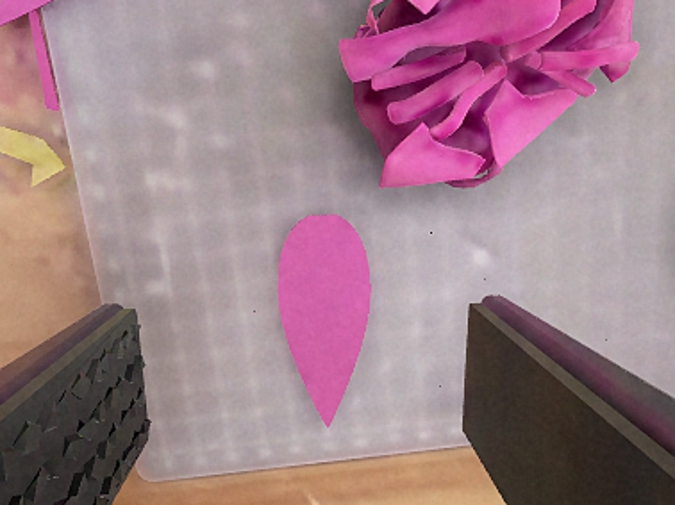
Question: From the wrist cam's point of view, where is the pink flower at (x=488, y=63) relative to the gripper's aim, horizontally and vertically?
Answer: right 3.9 cm, up 5.6 cm

Question: In the end effector's frame, what is the left/right and up/down move toward the spot at pixel (x=354, y=414)?
Answer: right 1.5 cm, down 4.0 cm

Question: Would the pink petal at (x=329, y=295) remain out ahead of the end effector after it moves 2.4 cm forward?
Answer: yes

Question: Would a 4 cm advance of the TCP along its approach vector fall short of the pink flower at (x=488, y=63)?
Answer: no

Question: Distance from the jaw tips to the spot at pixel (x=354, y=414) along the approach axis?
Answer: around 5.6 cm

Question: Relative to my gripper, is the spot at pixel (x=631, y=320) on the left or the right?
Answer: right

